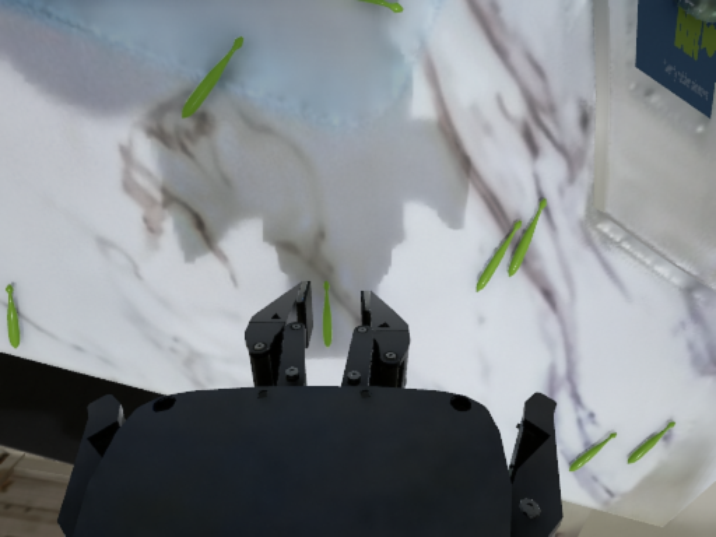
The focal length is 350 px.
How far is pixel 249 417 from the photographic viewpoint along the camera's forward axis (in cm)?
7.1

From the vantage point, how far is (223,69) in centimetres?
15.9

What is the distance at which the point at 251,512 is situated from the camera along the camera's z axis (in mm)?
54

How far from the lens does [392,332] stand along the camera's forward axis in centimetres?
13.2

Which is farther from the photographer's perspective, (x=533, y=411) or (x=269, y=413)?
(x=533, y=411)

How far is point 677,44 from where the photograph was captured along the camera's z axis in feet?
0.47

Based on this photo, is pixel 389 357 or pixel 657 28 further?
pixel 657 28

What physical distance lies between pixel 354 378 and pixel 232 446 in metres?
0.05

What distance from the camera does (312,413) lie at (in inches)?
2.85

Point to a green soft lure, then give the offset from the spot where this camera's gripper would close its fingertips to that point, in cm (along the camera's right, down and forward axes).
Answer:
(327, 337), offset (-0.7, 2.1, 3.1)

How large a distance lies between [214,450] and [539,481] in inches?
2.76

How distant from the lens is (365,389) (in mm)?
79

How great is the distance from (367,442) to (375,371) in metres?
0.07

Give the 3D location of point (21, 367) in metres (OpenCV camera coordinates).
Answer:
(-0.425, 0.125, 0.448)

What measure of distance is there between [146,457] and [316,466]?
0.100ft

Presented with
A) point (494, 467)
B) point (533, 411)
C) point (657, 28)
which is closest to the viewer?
point (494, 467)

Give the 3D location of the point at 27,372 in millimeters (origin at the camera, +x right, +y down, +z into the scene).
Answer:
(-422, 133, 451)

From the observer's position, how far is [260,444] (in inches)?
2.58
